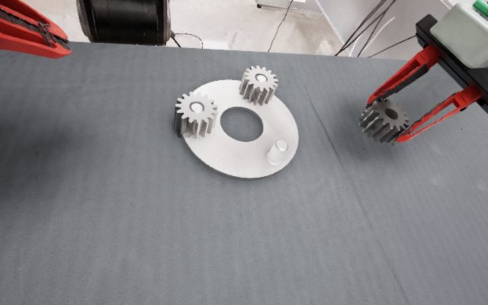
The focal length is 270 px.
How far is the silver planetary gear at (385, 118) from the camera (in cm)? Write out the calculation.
True span ≈ 4.7 cm
Endpoints: (367, 137), (399, 106)
Span in pixels = sqrt((399 - 367)^2 + (137 - 106)^2) = 45 px
Distance from the camera = focal length * true span / span in pixels = 270 * 4.7 / 45 = 28.2 cm
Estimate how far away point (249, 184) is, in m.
0.27
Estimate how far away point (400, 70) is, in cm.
27.0
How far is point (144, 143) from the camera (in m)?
0.27
